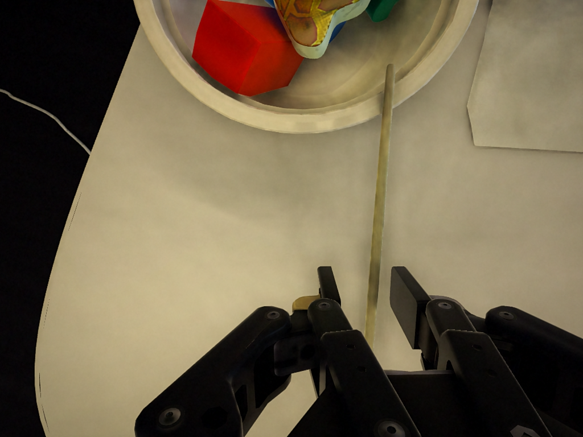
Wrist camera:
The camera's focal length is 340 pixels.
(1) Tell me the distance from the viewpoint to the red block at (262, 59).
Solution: about 147 mm
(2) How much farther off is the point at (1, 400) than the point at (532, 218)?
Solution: about 814 mm
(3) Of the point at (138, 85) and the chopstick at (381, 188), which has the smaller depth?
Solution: the chopstick at (381, 188)
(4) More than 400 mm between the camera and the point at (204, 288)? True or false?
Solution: false
